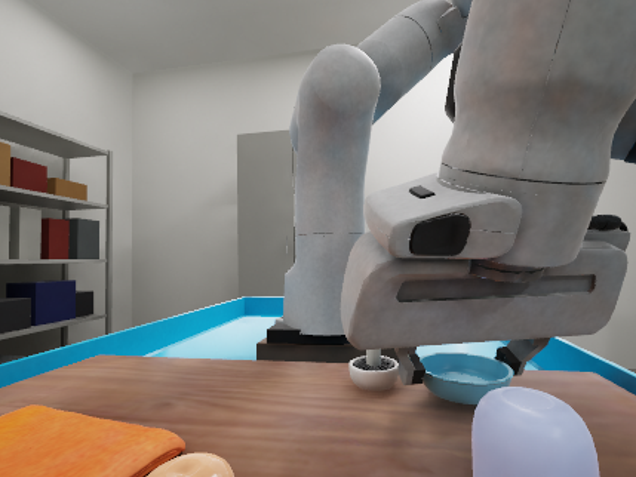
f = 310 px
Operator: Can you tell how far pixel <362, 122> is from the camera?
1) 0.41 m
2) 0.19 m
Robot: 1
Operator: distance camera pixel <525, 171>
1) 0.14 m
2) 0.21 m
Robot: 1
Operator: Need depth of pixel <365, 387> from the camera.
1) 0.13 m
2) 0.55 m
3) 1.14 m
4) 0.26 m
Robot: 4
Operator: What is the depth value of pixel <338, 142>?
1) 0.42 m
2) 0.21 m
3) 1.62 m
4) 0.83 m
Robot: 1
Operator: Give the 3D distance separating pixel <365, 387> and pixel <338, 142>.
1) 0.09 m
2) 0.30 m
3) 0.05 m
4) 0.17 m
Robot: 2
Operator: What's the z-distance of pixel <270, 301> from the camera?
1) 0.86 m
2) 1.79 m
Robot: 1
